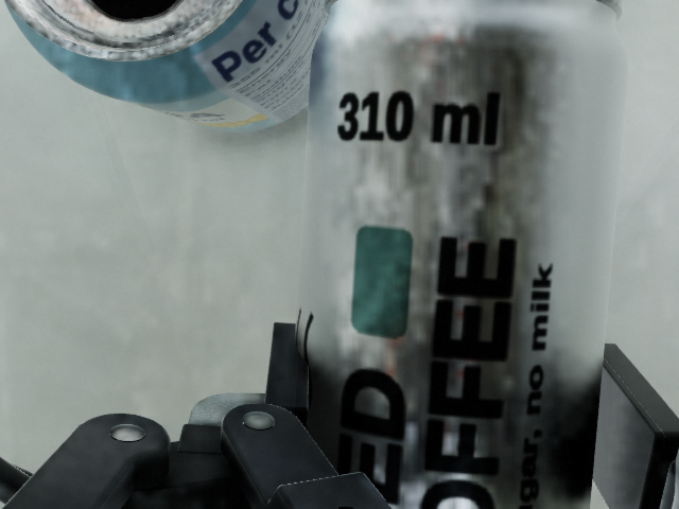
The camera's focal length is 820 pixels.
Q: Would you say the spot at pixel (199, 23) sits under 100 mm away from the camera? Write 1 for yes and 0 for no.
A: 0
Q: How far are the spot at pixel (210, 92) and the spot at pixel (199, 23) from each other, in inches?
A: 0.7 in
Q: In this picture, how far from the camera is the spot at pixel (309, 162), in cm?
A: 14.9 cm
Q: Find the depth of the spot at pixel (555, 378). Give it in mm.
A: 135 mm
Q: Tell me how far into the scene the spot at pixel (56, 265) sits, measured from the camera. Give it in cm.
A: 27.2 cm
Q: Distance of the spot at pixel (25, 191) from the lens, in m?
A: 0.270 m
